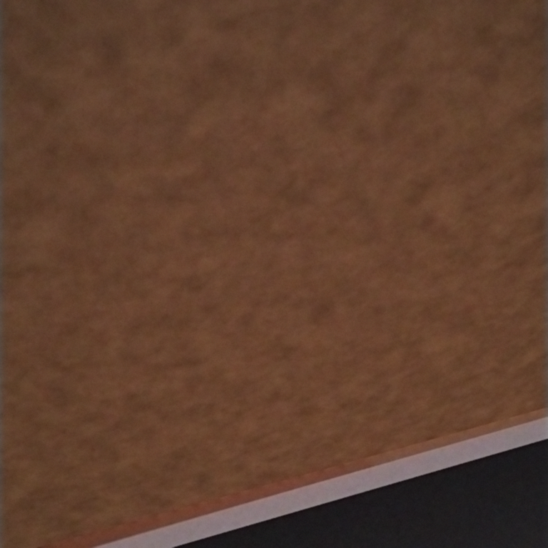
- estimated depth of the surface at x=312, y=82: 6 inches
- 3D dist the surface at x=258, y=154 to the surface at x=392, y=414: 4 inches
- camera-to-surface at x=108, y=160 distance: 6 inches
- camera depth of the surface at x=392, y=414: 10 inches
